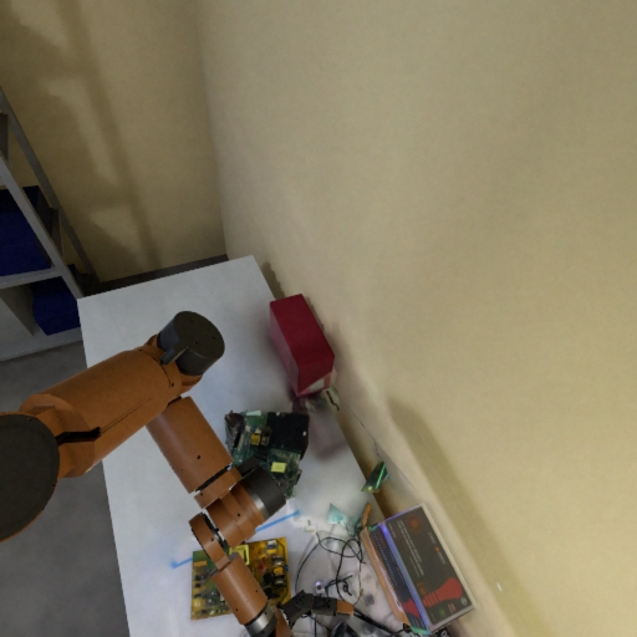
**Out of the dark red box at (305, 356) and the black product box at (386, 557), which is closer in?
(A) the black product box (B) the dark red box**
A

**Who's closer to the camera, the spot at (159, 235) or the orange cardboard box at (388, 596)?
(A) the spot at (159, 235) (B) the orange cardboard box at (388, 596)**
B

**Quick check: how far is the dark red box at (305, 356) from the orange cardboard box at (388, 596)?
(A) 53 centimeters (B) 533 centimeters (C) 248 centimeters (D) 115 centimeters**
A

